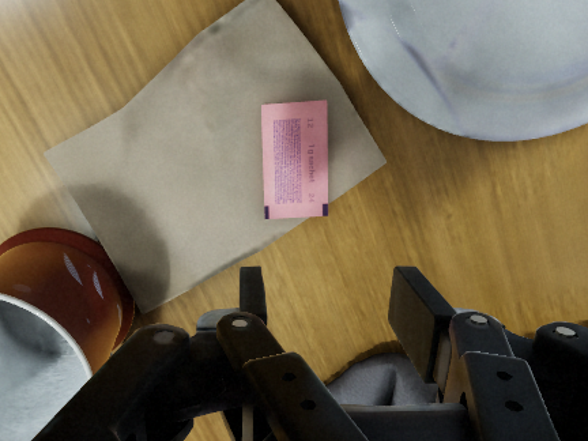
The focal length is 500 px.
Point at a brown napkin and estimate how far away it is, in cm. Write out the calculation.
Position in the image: (200, 180)
Opposite edges: (95, 234), (330, 71)
Span in pixels = √((330 - 95)² + (234 - 71)²) = 286 px
Actual span ≈ 15.2 cm
Depth = focal length · actual span / span in pixels = 500 · 15.2 / 286 = 26.6 cm
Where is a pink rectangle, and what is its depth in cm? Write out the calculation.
Position in the image: (297, 174)
Opposite edges: (293, 102), (297, 217)
Span in pixels = √((297 - 293)² + (217 - 102)²) = 115 px
Actual span ≈ 6.0 cm
Depth = focal length · actual span / span in pixels = 500 · 6.0 / 115 = 26.1 cm
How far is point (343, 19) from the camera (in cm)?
24.0
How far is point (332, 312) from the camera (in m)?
0.300
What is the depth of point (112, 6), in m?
0.242
